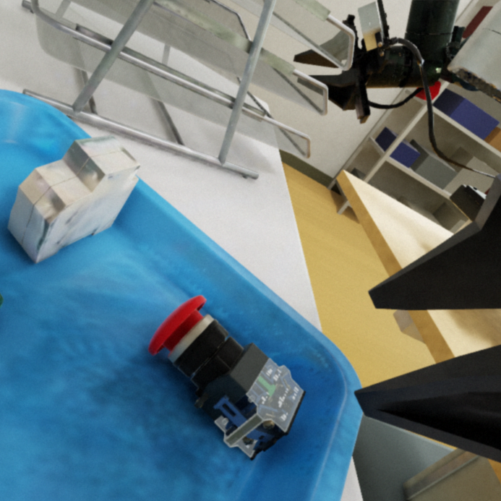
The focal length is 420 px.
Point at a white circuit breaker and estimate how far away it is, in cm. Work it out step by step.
Position in the image: (98, 190)
Endpoints: (15, 238), (132, 155)
Apparent span = sqrt((132 - 15)**2 + (238 - 155)**2) = 143 px
Physical span ~ 7.8 cm
Depth = focal length * physical span / apparent span = 420 * 7.8 / 143 = 22.9 cm
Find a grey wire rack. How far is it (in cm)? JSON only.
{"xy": [118, 17], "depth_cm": 34.3}
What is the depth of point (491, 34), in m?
0.111
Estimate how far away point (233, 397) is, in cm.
19.2
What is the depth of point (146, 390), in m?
0.198
